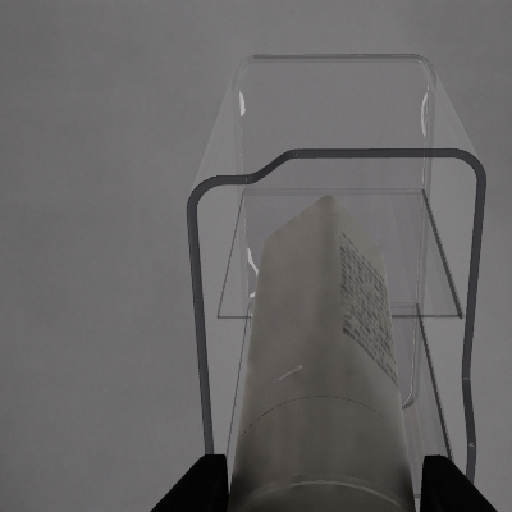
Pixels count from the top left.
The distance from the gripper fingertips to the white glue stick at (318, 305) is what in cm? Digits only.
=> 3.2
